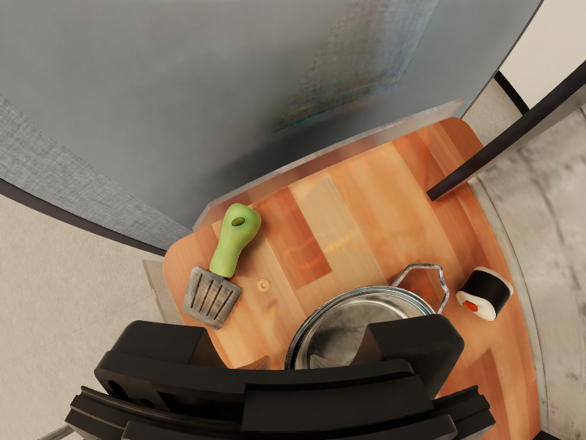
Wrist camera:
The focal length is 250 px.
1. I'd like the distance from the camera to the point at column 25, row 160. [inches]
About 4.4 in from the camera.
2. Is it more than 5.1 in from the camera to the point at column 344, row 181?
yes
3. Say which is more distant from the camera: the point at column 307, row 347 or the point at column 450, row 420.
The point at column 307, row 347 sits farther back.
